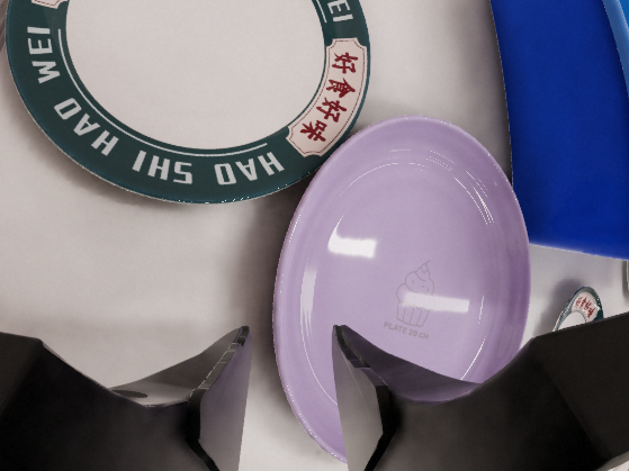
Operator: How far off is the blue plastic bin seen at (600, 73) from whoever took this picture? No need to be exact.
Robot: That's 20 cm.
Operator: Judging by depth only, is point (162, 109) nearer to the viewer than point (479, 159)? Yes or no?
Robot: Yes.
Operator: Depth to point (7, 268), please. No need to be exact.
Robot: It's 12 cm away.
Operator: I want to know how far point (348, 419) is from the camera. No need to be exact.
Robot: I'd say 10 cm.
